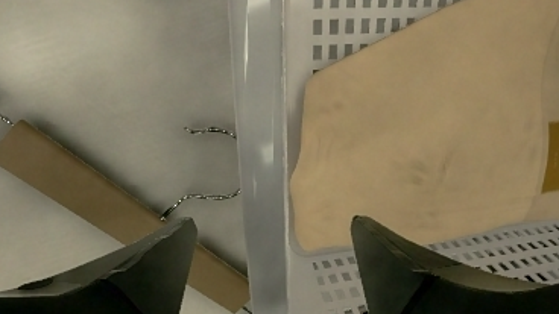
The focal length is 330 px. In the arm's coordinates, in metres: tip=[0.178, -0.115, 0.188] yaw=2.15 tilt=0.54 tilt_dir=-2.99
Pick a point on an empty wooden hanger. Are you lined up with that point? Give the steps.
Empty wooden hanger: pixel (47, 173)
Where the gripper would land: (241, 155)
Offset right in the image ≈ -0.114 m
Offset up in the image ≈ 0.005 m (as if seen from straight overhead; perspective puts the point's pixel below the landing spot)
Image right, in the arm's axes = (cos(yaw), sin(yaw)) = (cos(2.15), sin(2.15)) = (-0.547, 0.837)
Image up, in the arm's axes = (-sin(yaw), cos(yaw)) = (-0.837, -0.547)
Move = offset right × image right + offset up × image up = -0.114 × (-0.547, 0.837) + 0.005 × (-0.837, -0.547) = (0.058, -0.098) m
New position = tip + move = (0.178, -0.115) + (0.058, -0.098) = (0.236, -0.213) m
Distance to move = √(0.058² + (-0.098)²) = 0.114 m
Lined up (within 0.02 m)? 0.114 ≥ 0.02, so no
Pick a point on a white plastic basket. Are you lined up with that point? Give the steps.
White plastic basket: pixel (277, 11)
Where the gripper would land: (241, 155)
Offset right in the image ≈ 0.002 m
Offset up in the image ≈ 0.076 m
Image right, in the arm's axes = (cos(yaw), sin(yaw)) = (cos(2.15), sin(2.15)) = (-0.547, 0.837)
Image up, in the arm's axes = (-sin(yaw), cos(yaw)) = (-0.837, -0.547)
Move = offset right × image right + offset up × image up = 0.002 × (-0.547, 0.837) + 0.076 × (-0.837, -0.547) = (-0.065, -0.040) m
New position = tip + move = (0.178, -0.115) + (-0.065, -0.040) = (0.113, -0.155) m
Distance to move = √((-0.065)² + (-0.040)²) = 0.076 m
Lined up (within 0.02 m)? 0.076 ≥ 0.02, so no
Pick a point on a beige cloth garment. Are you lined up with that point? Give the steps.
Beige cloth garment: pixel (526, 135)
Where the gripper would land: (241, 155)
Offset right in the image ≈ 0.216 m
Offset up in the image ≈ -0.002 m
Image right, in the arm's axes = (cos(yaw), sin(yaw)) = (cos(2.15), sin(2.15)) = (-0.547, 0.837)
Image up, in the arm's axes = (-sin(yaw), cos(yaw)) = (-0.837, -0.547)
Move = offset right × image right + offset up × image up = 0.216 × (-0.547, 0.837) + (-0.002) × (-0.837, -0.547) = (-0.116, 0.182) m
New position = tip + move = (0.178, -0.115) + (-0.116, 0.182) = (0.062, 0.067) m
Distance to move = √((-0.116)² + 0.182²) = 0.216 m
Lined up (within 0.02 m)? 0.216 ≥ 0.02, so no
